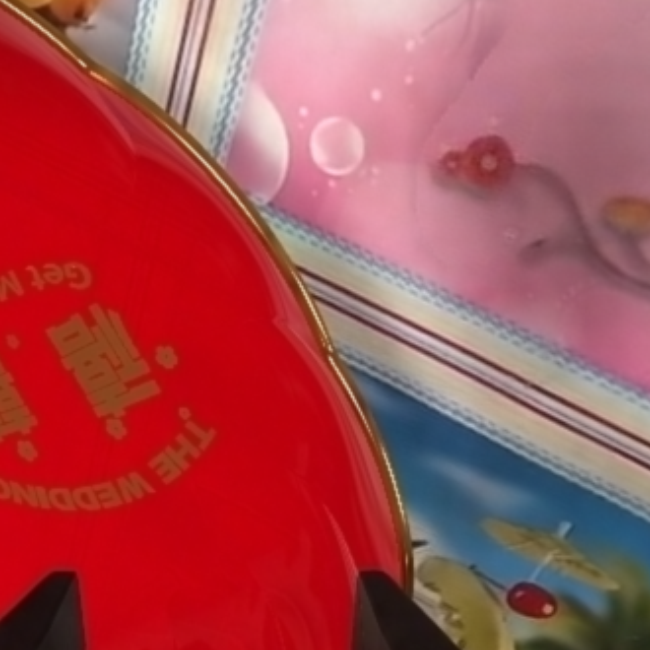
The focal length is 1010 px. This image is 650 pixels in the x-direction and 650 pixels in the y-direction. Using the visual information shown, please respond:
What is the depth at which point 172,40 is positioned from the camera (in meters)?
0.184

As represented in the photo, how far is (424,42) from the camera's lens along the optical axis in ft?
0.553

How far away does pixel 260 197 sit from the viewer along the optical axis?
7.50 inches

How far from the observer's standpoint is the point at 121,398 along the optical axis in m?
0.219

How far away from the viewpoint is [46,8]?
0.191 m

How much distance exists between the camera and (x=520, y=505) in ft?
0.643

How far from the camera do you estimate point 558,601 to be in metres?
0.201

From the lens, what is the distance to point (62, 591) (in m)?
0.099

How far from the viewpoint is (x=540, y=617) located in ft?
0.670
